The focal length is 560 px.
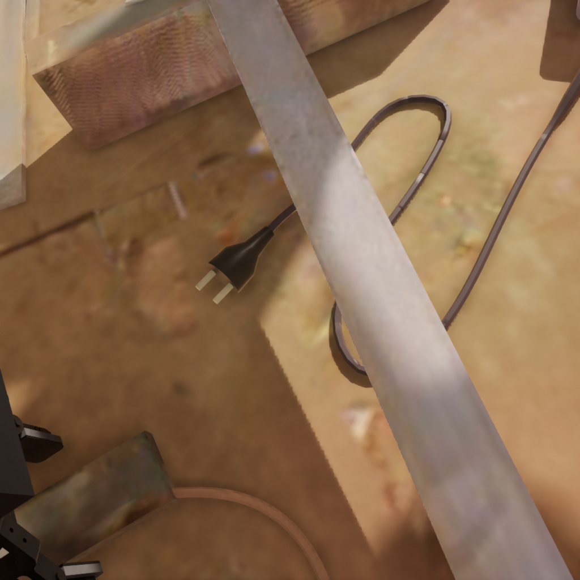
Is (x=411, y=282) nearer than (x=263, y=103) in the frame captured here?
Yes

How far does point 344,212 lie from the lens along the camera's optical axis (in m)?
0.339

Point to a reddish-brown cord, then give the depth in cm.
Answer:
(300,541), 32.9 cm

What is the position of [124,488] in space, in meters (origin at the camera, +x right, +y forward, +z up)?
(-0.106, 0.358, -0.127)

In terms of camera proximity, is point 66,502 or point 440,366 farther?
point 66,502

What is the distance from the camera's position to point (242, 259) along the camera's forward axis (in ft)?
1.316

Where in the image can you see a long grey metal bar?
(430, 405)

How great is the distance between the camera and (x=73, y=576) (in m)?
0.303

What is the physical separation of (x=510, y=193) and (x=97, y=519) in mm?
359

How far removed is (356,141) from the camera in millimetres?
456

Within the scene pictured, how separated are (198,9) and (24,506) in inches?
15.25

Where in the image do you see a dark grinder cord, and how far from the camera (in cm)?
(237,263), 40.0 cm

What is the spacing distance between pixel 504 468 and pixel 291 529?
5.24 inches

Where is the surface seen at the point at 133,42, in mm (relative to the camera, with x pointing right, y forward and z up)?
(-125, 447, 198)

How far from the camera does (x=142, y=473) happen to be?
14.17 inches

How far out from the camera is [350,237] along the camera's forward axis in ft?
1.088

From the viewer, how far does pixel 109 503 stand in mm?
355

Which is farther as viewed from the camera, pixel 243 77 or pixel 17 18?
pixel 17 18

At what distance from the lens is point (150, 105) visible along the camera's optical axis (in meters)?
0.500

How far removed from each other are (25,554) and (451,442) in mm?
215
